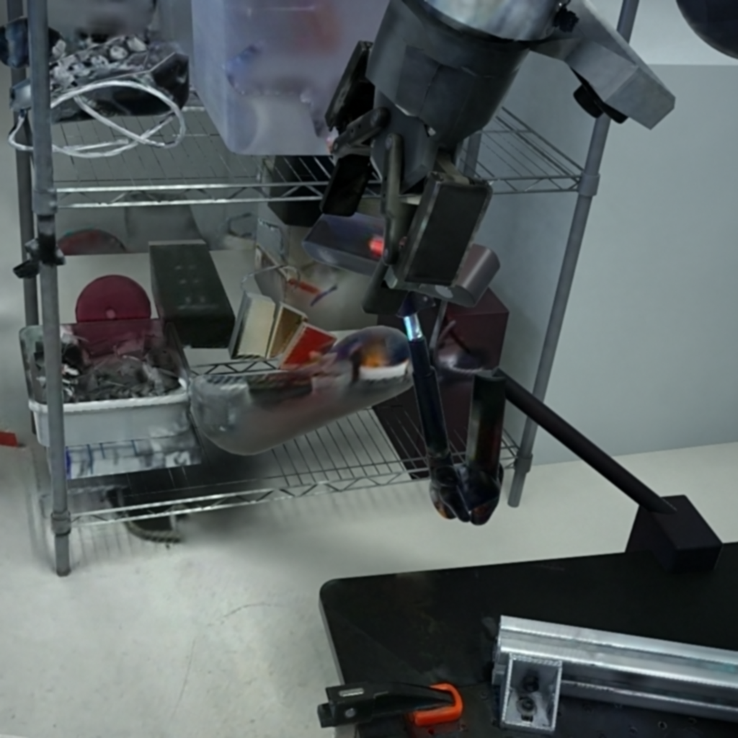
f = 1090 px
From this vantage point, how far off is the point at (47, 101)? I'd say 4.8ft.
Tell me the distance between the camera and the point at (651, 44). 6.5ft or so.
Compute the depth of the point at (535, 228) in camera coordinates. Close to 7.1ft.
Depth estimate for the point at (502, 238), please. The point at (502, 238) sits about 7.6ft away.
